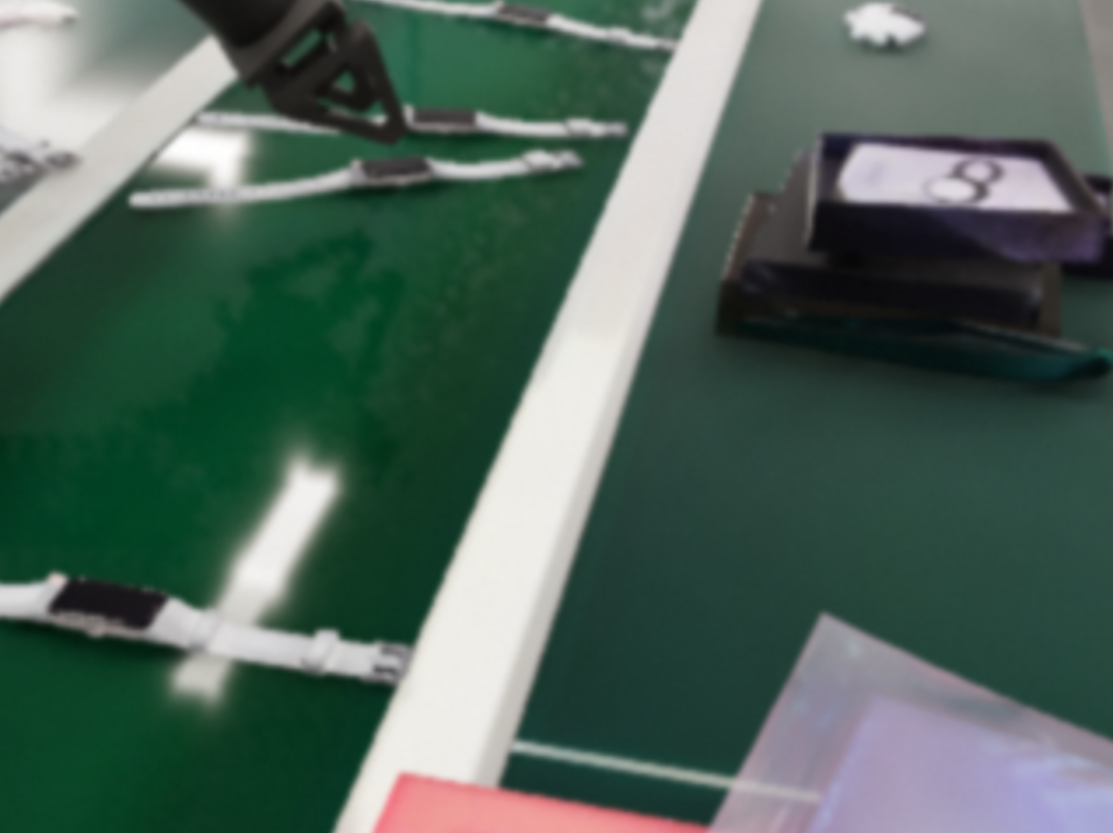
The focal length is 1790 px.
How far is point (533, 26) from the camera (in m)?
1.345
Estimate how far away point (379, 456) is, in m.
0.814
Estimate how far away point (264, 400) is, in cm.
84.7
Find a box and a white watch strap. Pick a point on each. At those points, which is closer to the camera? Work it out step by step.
Box: at (911, 208), depth ~ 89.2 cm
White watch strap: at (288, 190), depth ~ 105.2 cm
Compare the depths: 89.2 < 105.2
Answer: box
